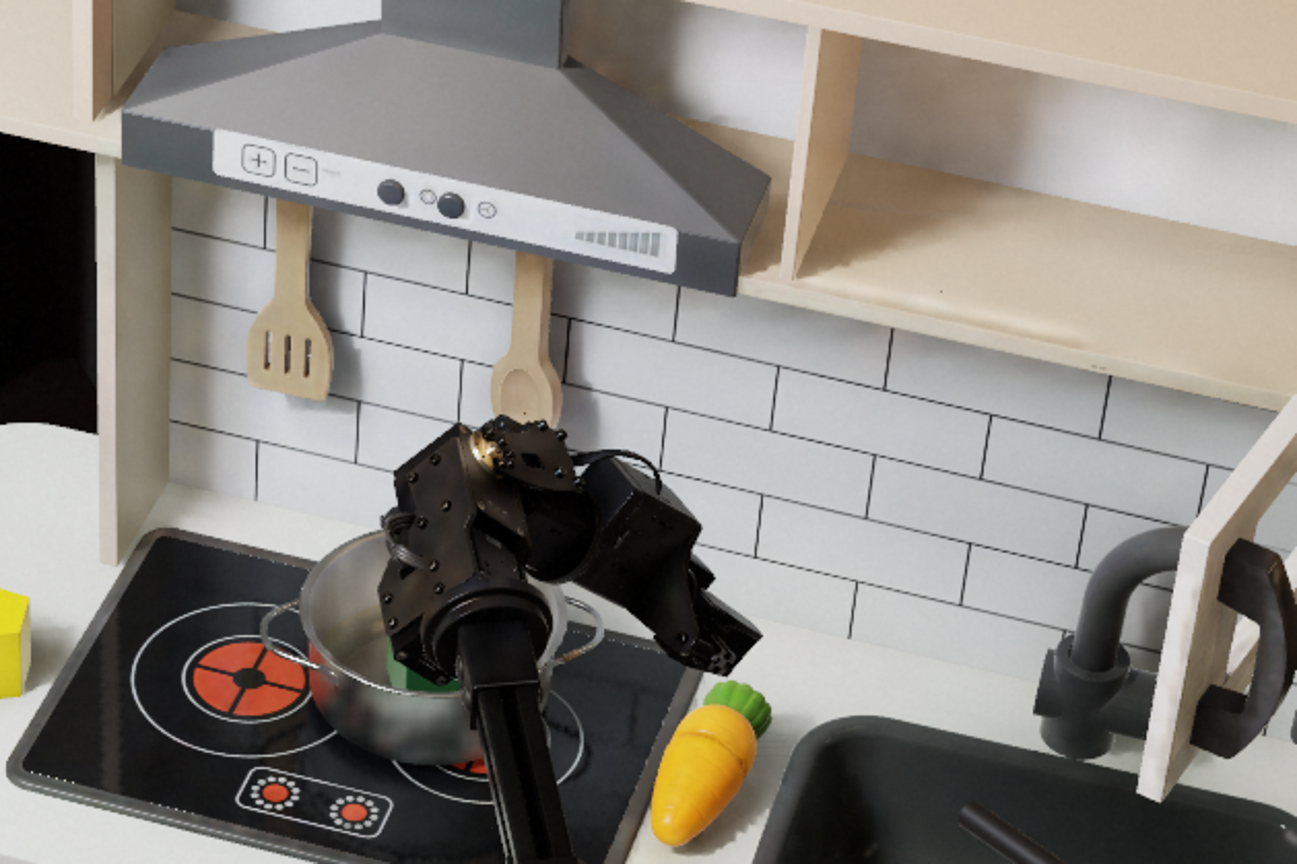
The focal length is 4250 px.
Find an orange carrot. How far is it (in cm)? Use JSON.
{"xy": [691, 761], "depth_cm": 186.8}
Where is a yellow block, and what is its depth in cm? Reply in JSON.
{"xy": [3, 654], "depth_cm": 191.1}
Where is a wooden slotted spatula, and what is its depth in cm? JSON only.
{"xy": [291, 304], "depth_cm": 194.6}
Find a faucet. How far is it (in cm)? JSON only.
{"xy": [1135, 566], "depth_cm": 186.3}
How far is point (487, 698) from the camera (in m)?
1.506
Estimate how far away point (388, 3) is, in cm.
178.5
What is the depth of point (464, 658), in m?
1.519
